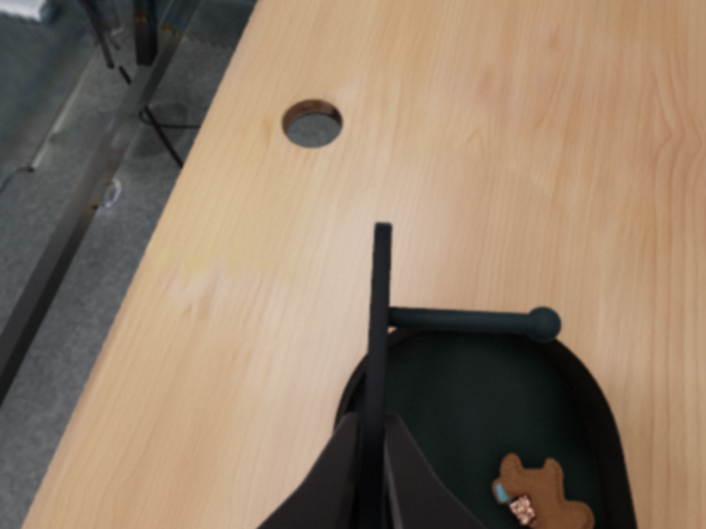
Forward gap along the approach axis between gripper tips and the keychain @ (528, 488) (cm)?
Approx. 9.7 centimetres
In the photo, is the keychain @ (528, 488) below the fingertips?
Yes
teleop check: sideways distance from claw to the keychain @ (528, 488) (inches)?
Right by 3.4 inches
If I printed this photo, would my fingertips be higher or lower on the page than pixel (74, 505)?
Higher
